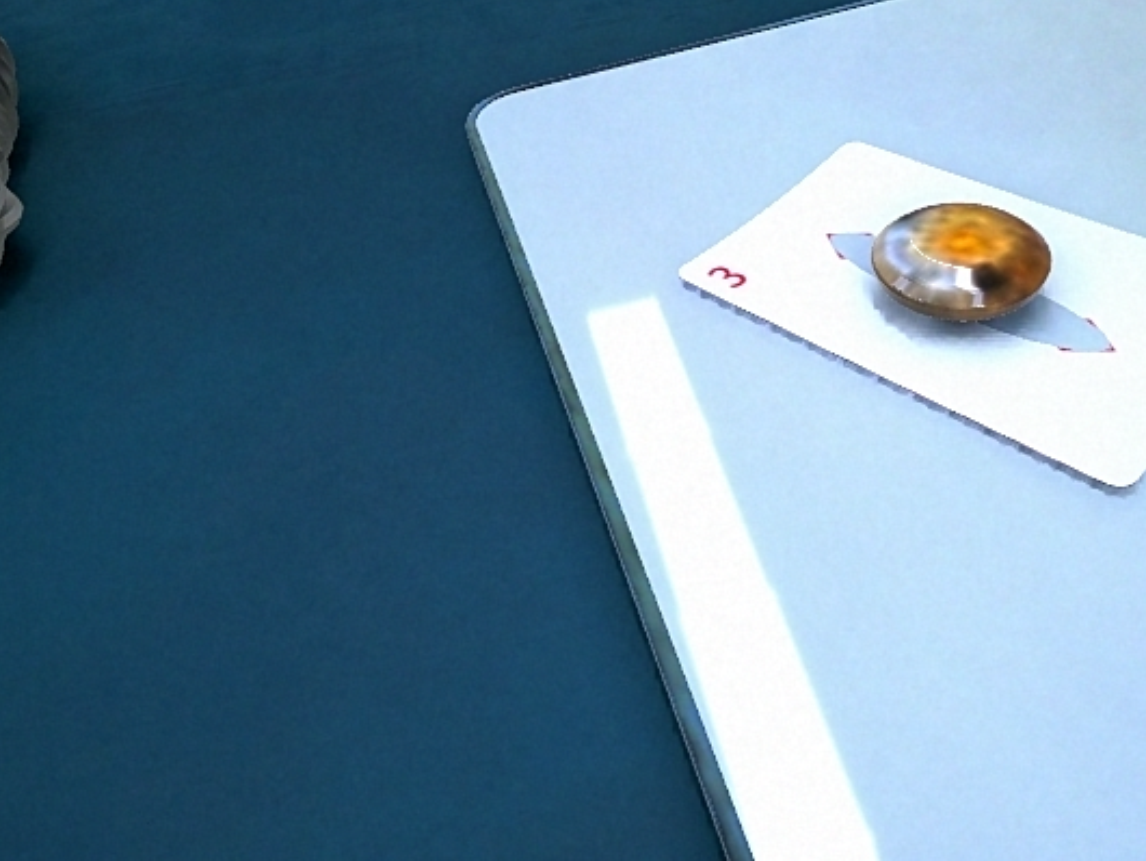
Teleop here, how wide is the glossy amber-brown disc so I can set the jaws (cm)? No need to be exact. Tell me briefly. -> 3 centimetres or so.
